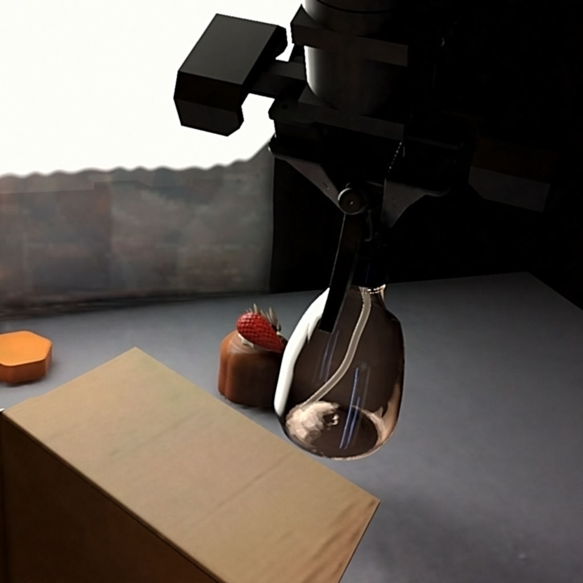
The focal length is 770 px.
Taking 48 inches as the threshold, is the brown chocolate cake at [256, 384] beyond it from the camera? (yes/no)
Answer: No.
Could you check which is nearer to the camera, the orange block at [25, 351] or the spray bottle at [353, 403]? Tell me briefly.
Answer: The spray bottle is closer to the camera.
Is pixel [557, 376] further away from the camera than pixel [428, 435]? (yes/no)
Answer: Yes.
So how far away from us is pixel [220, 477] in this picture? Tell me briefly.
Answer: Roughly 10.4 inches.
